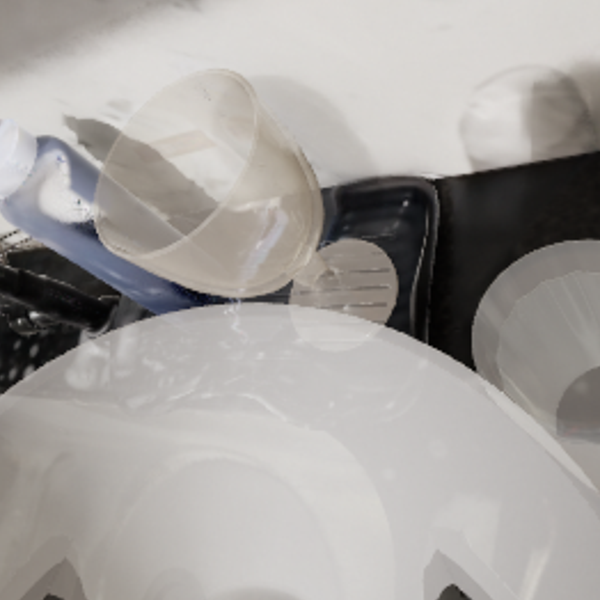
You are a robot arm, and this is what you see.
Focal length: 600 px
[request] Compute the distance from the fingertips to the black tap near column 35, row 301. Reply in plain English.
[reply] The distance separating the black tap near column 35, row 301 from the fingertips is 15.6 in.
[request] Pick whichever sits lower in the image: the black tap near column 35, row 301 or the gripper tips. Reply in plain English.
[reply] In the image, the gripper tips appear lower than the black tap near column 35, row 301.
